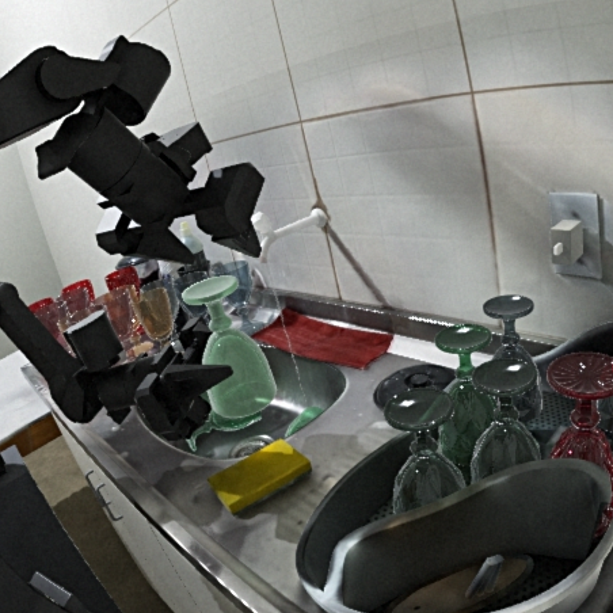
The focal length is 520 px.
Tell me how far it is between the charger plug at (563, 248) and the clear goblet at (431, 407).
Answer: Roughly 0.282 meters in a straight line.
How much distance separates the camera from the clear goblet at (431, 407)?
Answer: Somewhere near 0.444 meters.
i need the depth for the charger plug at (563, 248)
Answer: Maybe 0.568 meters.
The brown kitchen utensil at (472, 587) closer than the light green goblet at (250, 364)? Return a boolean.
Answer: true
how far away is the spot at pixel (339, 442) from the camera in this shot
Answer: Estimated at 0.691 meters.
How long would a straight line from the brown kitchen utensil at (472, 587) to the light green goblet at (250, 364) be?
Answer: Roughly 0.342 meters.
